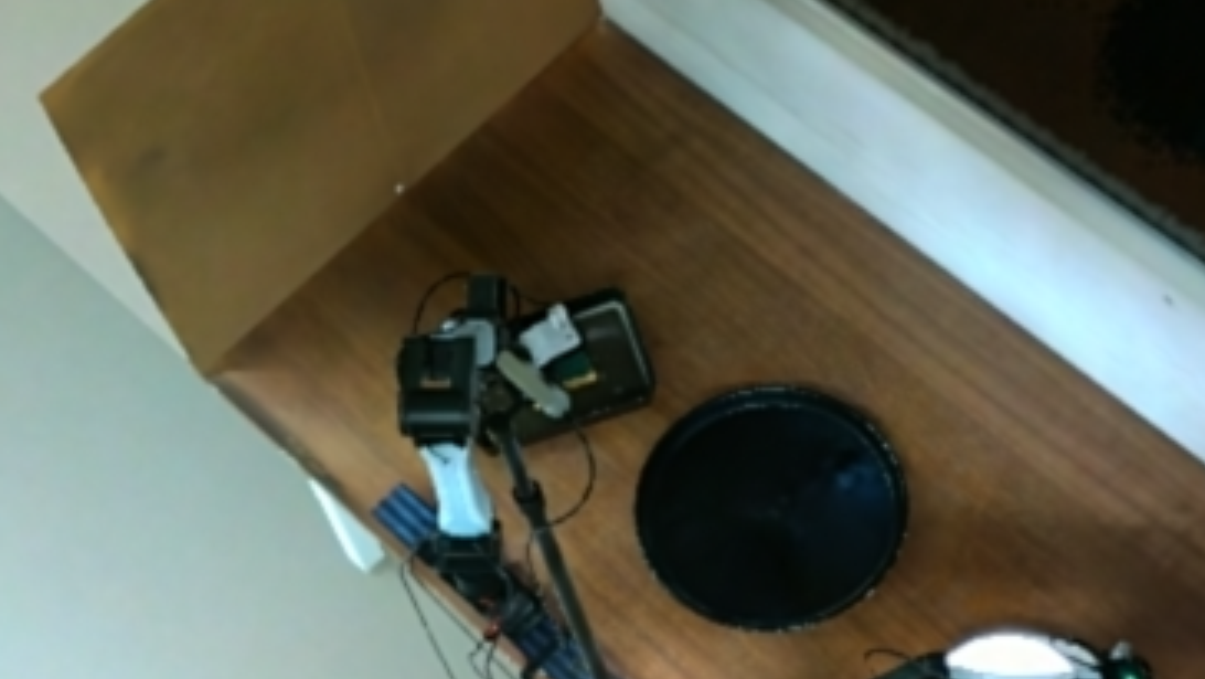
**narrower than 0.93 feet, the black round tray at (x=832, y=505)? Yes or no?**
No.

